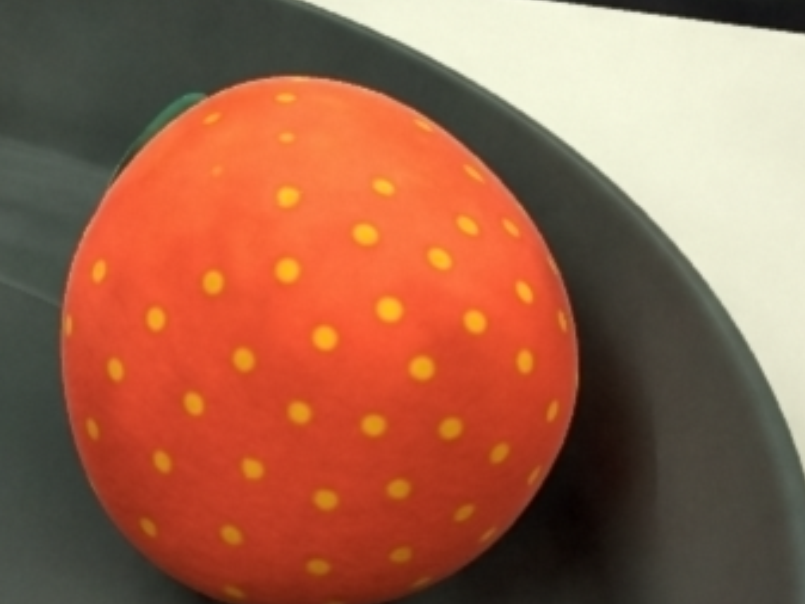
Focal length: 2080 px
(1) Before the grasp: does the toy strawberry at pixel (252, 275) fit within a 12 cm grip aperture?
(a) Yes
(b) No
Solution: (a) Yes
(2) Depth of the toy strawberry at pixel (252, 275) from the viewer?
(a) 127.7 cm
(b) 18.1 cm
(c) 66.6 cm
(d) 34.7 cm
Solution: (b) 18.1 cm
